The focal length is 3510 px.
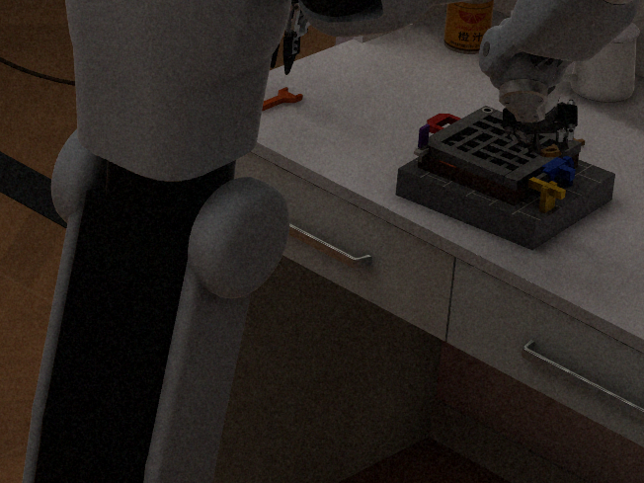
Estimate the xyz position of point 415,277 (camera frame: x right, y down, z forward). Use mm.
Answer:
(121, 46, 4528)

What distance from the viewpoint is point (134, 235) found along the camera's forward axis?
4108mm

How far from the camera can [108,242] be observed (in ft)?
13.56

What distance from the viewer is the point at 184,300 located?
4.09m

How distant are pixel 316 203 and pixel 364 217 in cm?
8.7

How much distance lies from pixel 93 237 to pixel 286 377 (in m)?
1.03

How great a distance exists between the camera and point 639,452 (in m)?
5.17

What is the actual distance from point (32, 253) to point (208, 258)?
1.89 meters

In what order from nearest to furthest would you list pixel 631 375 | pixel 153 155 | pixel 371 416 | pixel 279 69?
pixel 153 155 < pixel 631 375 < pixel 279 69 < pixel 371 416

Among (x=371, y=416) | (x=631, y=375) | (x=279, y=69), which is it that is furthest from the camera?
(x=371, y=416)

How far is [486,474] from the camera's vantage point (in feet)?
17.70

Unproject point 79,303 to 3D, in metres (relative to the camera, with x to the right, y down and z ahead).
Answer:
(-0.288, 0.074, 4.176)

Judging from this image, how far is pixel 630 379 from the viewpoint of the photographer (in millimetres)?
4314

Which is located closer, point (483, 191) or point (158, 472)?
point (158, 472)

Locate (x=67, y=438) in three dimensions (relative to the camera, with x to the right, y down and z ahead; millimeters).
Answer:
(-306, 236, 4222)

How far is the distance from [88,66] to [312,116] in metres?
0.78

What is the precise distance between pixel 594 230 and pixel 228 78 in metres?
0.72

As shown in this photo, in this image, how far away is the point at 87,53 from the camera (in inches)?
157.26

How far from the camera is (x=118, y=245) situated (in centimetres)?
412.6

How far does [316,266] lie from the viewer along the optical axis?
4655mm

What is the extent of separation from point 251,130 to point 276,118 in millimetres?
650

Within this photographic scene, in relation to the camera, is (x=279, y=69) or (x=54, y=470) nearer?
(x=54, y=470)

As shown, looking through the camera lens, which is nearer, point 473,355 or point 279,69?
point 473,355
